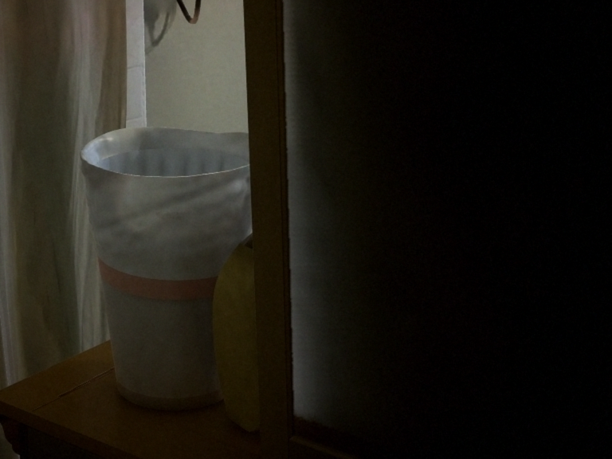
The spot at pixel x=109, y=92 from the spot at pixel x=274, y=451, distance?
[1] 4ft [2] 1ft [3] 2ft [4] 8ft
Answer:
1
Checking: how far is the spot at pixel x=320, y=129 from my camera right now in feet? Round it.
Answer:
4ft
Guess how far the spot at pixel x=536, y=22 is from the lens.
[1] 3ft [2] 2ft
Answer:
1
